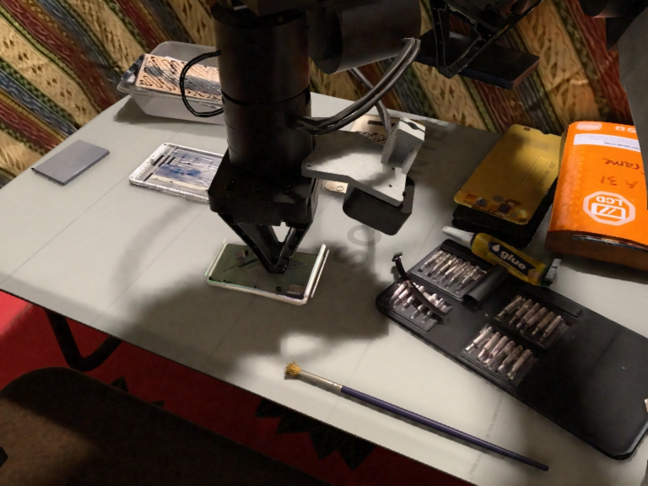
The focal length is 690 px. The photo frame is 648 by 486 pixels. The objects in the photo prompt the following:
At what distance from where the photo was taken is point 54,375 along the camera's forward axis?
602 millimetres

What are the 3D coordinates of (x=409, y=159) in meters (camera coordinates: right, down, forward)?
(0.058, -0.056, 0.465)

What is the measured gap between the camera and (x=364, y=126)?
27.56 inches

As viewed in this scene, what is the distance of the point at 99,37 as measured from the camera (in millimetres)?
821

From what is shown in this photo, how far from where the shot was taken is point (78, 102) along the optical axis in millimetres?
869

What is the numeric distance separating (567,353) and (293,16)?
287mm

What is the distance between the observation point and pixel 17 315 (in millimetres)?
808

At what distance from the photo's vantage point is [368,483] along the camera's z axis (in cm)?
63.0

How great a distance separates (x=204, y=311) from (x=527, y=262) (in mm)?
249

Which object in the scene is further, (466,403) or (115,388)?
(115,388)

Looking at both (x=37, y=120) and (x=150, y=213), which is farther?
(x=37, y=120)

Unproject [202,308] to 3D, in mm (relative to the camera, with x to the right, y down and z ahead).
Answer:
(-91, 49, 519)

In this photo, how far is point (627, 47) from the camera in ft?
0.895

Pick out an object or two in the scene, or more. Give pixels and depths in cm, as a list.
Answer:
- black phone (494, 69): 58.3 cm

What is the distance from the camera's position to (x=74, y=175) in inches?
25.46

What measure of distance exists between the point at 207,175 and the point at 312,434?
27.1 centimetres

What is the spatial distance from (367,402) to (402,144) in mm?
172

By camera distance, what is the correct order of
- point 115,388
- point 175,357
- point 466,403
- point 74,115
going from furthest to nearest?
point 74,115 → point 115,388 → point 175,357 → point 466,403
